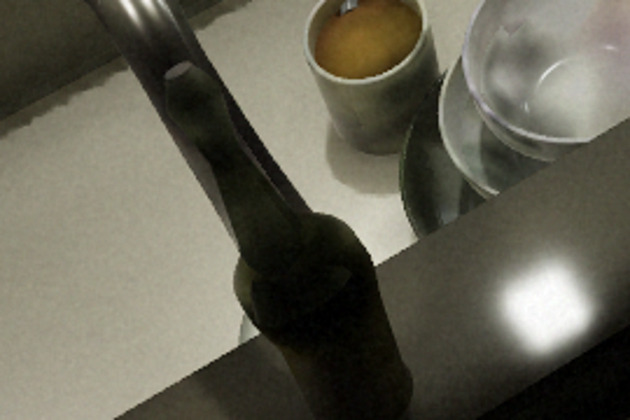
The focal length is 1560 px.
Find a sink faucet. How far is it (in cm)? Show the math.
Position in the image: (206, 106)
Edge pixels: (181, 63), (286, 270)
Size in the image = √((286 - 181)² + (270 - 63)²) = 232 px
Actual size ≈ 9.0 cm
Distance from the camera = focal length · actual size / size in the image = 1560 · 9.0 / 232 = 60.5 cm
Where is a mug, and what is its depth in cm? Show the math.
Position in the image: (365, 40)
Edge pixels: (312, 76), (435, 49)
Size in the image = √((435 - 312)² + (76 - 49)²) = 126 px
Actual size ≈ 8.4 cm
Distance from the camera = focal length · actual size / size in the image = 1560 · 8.4 / 126 = 104.0 cm
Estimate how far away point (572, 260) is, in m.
0.785
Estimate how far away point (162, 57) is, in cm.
66.9
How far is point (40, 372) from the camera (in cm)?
103.8
